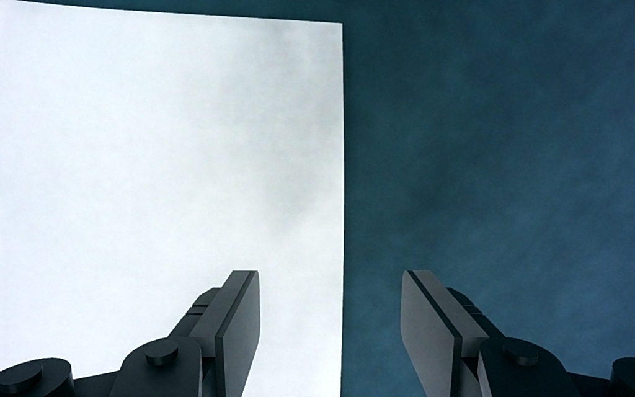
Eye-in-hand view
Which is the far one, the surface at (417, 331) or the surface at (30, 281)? surface at (30, 281)
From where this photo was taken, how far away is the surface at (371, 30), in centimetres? 13
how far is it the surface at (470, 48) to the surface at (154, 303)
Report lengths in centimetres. 16
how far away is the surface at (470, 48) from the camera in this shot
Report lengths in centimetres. 13
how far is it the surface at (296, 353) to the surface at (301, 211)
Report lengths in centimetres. 6
